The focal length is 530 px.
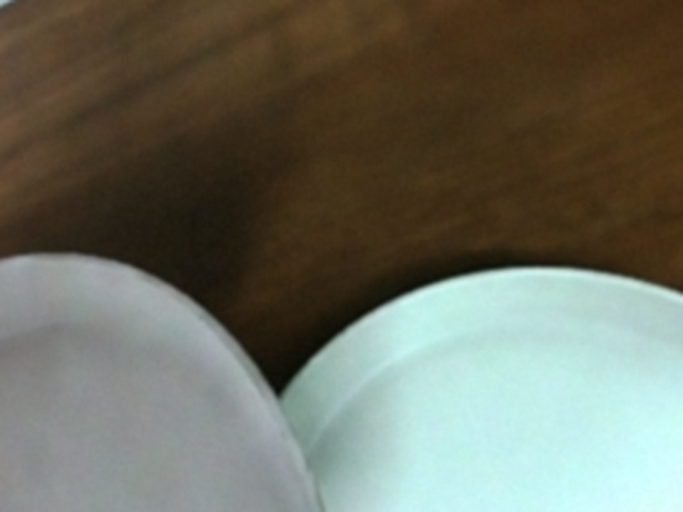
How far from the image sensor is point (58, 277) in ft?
0.45

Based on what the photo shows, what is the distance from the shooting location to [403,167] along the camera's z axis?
206 millimetres

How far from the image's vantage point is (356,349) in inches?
6.69

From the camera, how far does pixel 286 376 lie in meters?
0.19

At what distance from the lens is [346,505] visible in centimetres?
16.5

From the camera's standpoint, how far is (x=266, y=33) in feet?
0.83

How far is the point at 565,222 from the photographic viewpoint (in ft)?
0.59

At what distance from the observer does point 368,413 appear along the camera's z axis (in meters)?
0.17

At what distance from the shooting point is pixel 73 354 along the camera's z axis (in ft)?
0.47
